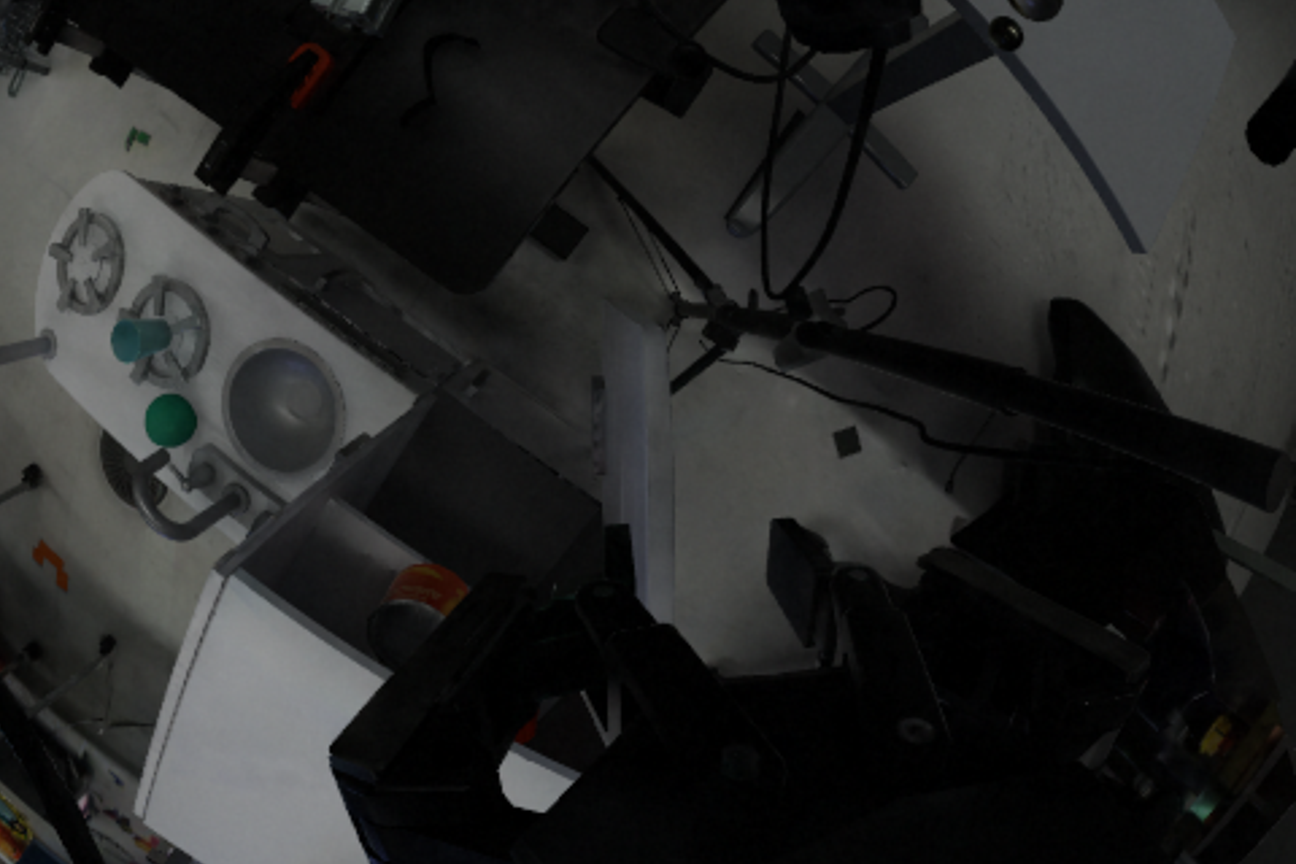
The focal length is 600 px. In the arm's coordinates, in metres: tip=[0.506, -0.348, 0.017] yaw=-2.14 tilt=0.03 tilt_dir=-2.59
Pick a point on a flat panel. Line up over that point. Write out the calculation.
Flat panel: at (646, 387)
Spot straight below the gripper: (665, 475)
Offset right in the image: about -0.010 m
Offset up in the image: about 0.040 m
Image right, in the arm's axes = (cos(yaw), sin(yaw)) = (cos(-2.14), sin(-2.14)) = (-0.539, -0.842)
Image up, in the arm's axes = (-sin(yaw), cos(yaw)) = (0.842, -0.539)
Move = offset right * image right + offset up * image up = -0.010 * (-0.539, -0.842) + 0.040 * (0.842, -0.539) = (0.039, -0.013) m
Target = tip + move = (0.506, -0.348) + (0.039, -0.013) = (0.545, -0.361) m
Length of the move = sqrt(0.039^2 + (-0.013)^2) = 0.041 m
Lined up to begin with (within 0.02 m)? 0.041 >= 0.02, so no
